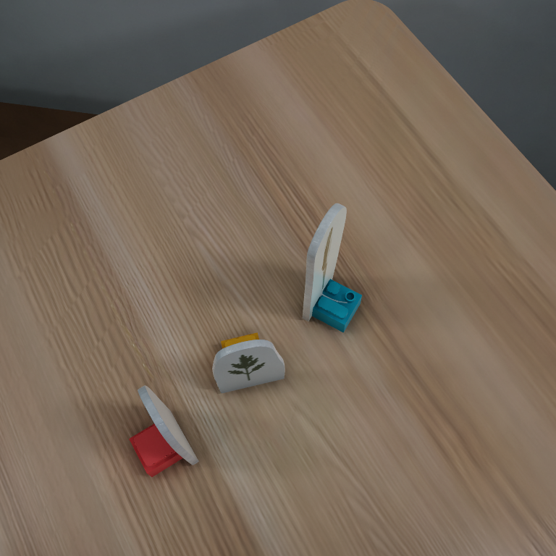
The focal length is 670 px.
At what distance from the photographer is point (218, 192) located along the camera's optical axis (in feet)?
2.116

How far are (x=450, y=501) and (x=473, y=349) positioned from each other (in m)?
0.128

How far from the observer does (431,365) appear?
56.6cm

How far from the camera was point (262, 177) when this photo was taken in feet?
2.134

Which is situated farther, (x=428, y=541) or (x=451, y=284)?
(x=451, y=284)

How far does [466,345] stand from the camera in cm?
57.2

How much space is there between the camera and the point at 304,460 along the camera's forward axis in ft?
1.757

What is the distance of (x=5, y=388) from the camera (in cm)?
56.8

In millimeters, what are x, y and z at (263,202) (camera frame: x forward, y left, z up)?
(639, 14, 72)

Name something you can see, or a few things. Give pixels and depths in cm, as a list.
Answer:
- narrow brown leaf white card (331,295): 57.4 cm
- white rounded slab (158,444): 52.1 cm

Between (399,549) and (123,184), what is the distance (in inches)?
16.18

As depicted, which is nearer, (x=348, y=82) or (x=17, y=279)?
(x=17, y=279)

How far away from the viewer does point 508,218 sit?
62.3 centimetres

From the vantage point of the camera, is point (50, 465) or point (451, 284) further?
point (451, 284)

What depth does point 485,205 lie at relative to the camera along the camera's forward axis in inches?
24.80

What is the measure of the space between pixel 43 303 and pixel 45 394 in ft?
0.277

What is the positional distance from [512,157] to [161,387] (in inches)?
15.71

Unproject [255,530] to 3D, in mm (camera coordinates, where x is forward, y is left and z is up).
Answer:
(514, 17, -194)
